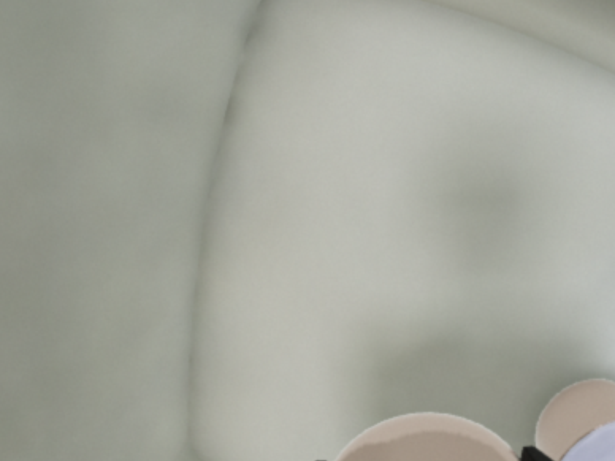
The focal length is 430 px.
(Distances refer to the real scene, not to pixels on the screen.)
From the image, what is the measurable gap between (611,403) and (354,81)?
161 millimetres

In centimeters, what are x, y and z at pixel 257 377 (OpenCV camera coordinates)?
(-2.4, 6.6, 18.7)

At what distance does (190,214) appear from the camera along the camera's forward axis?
6.43 inches

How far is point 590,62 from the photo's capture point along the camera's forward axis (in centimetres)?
13.2

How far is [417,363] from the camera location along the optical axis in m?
0.171

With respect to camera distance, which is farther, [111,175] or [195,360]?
[195,360]

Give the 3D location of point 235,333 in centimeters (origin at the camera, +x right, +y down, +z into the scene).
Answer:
(-3.3, 4.4, 18.4)

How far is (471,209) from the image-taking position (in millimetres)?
155

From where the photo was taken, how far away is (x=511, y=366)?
0.163 m

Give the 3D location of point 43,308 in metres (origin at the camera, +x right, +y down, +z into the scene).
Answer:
(-0.067, 0.016, 0.094)

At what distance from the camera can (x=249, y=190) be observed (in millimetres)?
170

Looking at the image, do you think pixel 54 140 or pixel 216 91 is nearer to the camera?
pixel 54 140

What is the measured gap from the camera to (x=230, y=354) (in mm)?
186

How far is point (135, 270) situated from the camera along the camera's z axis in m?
0.134

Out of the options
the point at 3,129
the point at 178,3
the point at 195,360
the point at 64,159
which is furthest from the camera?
the point at 195,360

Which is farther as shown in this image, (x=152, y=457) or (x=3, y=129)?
(x=152, y=457)

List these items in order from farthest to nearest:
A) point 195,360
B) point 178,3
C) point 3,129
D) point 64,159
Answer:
point 195,360 → point 178,3 → point 64,159 → point 3,129

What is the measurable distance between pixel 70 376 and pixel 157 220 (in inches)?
2.26

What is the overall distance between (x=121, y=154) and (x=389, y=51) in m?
0.099

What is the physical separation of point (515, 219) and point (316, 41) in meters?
0.103

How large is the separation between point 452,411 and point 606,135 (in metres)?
0.138

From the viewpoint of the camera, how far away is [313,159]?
0.163 metres

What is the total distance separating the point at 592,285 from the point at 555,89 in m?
0.084
